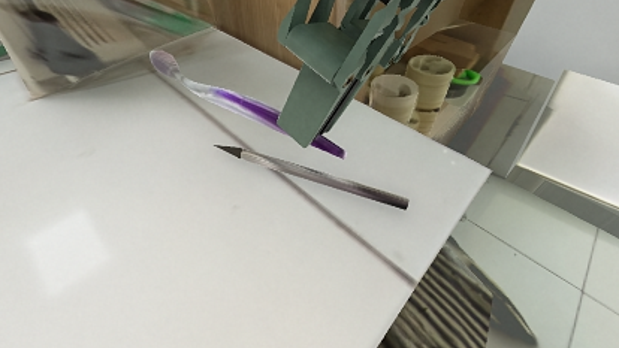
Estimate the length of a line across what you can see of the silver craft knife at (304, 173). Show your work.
Physical span ≈ 14.1 cm
Edge pixels: (214, 146), (408, 204)
Apparent span = √((408 − 214)² + (204 − 146)²) = 202 px
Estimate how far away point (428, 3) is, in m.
0.125
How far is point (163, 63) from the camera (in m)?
0.222
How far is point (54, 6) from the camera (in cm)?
23.5
